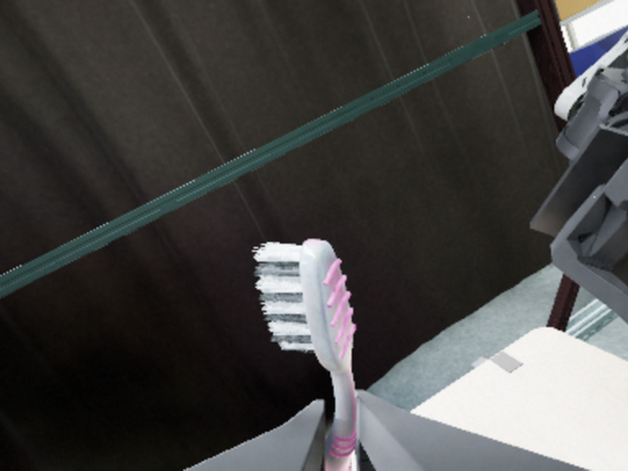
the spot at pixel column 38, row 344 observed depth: 108.3 centimetres
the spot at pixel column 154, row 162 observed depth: 113.3 centimetres
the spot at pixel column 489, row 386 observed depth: 42.0 centimetres
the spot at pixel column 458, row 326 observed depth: 160.1 centimetres
